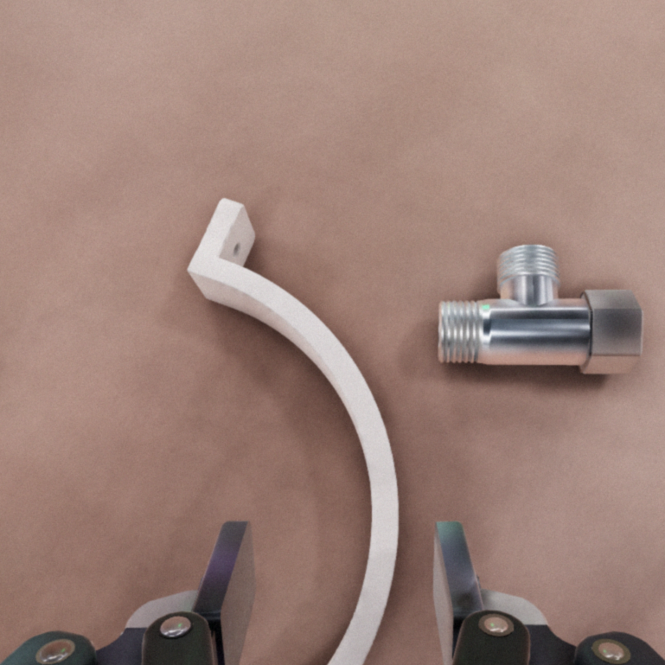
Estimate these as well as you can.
[INFO] the white curved bracket near (x=257, y=294) z-depth: 20.3 cm
[INFO] straight-line distance the white curved bracket near (x=257, y=294) to point (x=218, y=412): 4.2 cm
[INFO] dist point (x=148, y=289) to the silver metal pipe fitting near (x=496, y=335): 11.7 cm
[INFO] point (x=446, y=539) ↔ point (x=386, y=551) distance: 3.1 cm
[INFO] the silver metal pipe fitting near (x=496, y=335) z-depth: 19.8 cm
[INFO] point (x=397, y=528) or point (x=446, y=539) in front: point (x=446, y=539)
[INFO] distance from camera to point (x=525, y=439): 20.8 cm
